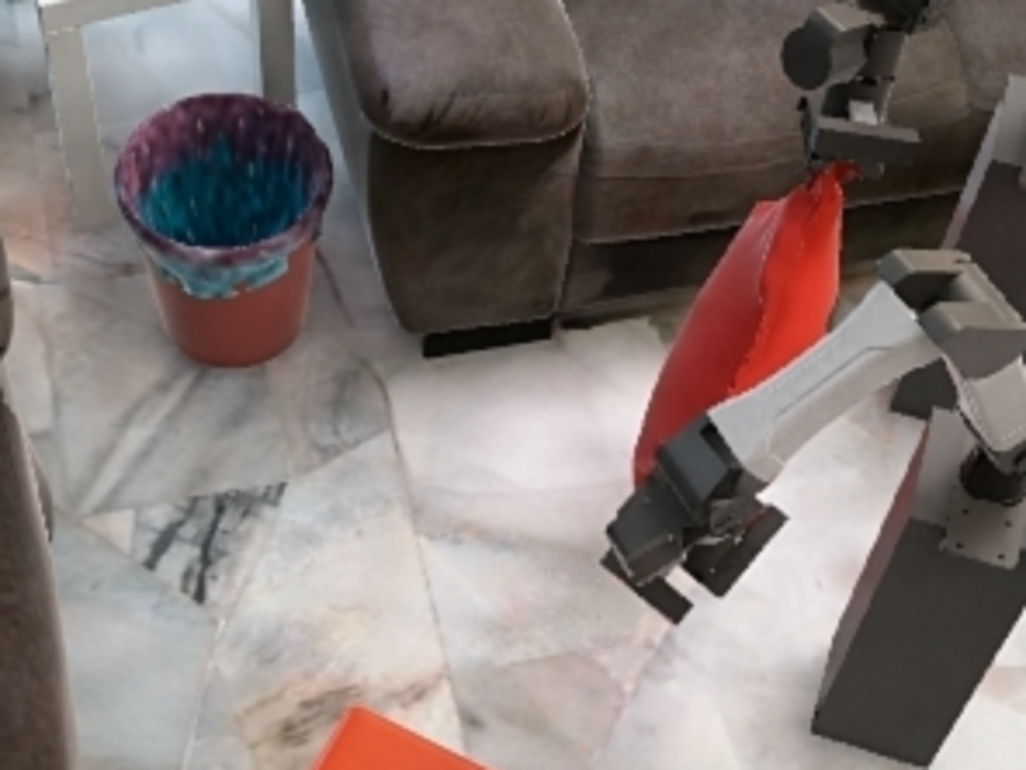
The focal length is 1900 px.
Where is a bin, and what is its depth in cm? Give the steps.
Pixel: (237, 341)
Edges: (160, 309), (307, 297)
Apparent size = √((307 - 160)² + (309 - 297)²) = 147 px
Actual size ≈ 20.0 cm
Depth = focal length · actual size / apparent size = 1900 · 20.0 / 147 = 258.5 cm
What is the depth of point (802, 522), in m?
2.449
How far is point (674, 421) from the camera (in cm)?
201.3
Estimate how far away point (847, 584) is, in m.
2.394
